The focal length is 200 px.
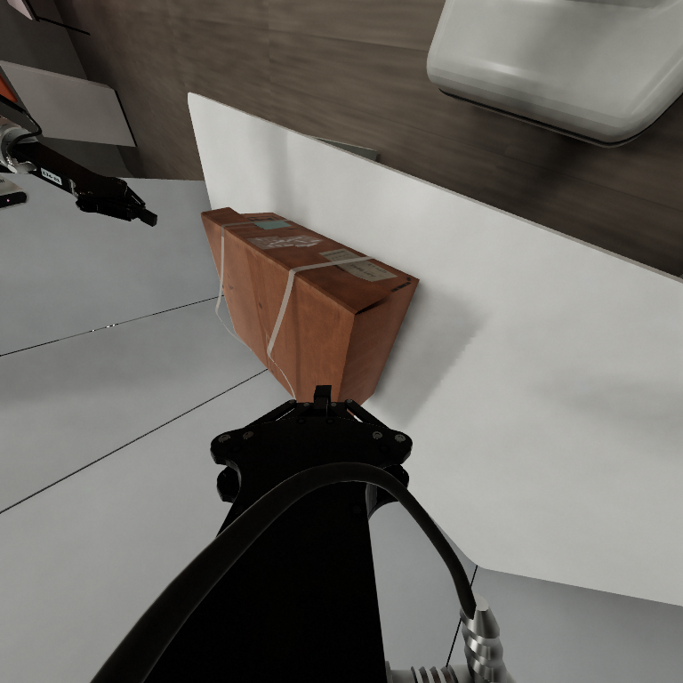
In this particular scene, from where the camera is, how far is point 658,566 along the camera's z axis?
227 mm

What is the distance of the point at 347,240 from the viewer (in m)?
0.345

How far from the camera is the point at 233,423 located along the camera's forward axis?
0.638 metres

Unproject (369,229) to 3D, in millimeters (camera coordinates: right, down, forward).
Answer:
(42, -168, 307)

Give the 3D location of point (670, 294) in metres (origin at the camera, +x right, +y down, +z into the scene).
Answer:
(0.247, -0.035, 0.153)

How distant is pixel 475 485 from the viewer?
0.369 metres

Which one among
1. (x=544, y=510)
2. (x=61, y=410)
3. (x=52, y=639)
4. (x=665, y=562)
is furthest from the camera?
(x=61, y=410)

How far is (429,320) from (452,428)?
0.198 m

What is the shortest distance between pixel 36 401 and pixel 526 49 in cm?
138.6

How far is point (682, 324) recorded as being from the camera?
15.5 centimetres

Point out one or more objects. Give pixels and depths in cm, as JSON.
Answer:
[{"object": "brown cardboard box", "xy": [301, 302], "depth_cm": 25.2}]

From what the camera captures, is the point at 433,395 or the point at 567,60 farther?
the point at 567,60

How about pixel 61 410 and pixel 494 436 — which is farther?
pixel 61 410

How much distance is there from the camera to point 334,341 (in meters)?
0.235

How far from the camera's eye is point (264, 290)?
1.025 ft

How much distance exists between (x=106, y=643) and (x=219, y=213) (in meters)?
0.776

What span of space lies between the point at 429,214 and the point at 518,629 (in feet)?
2.228

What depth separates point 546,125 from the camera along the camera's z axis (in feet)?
1.579
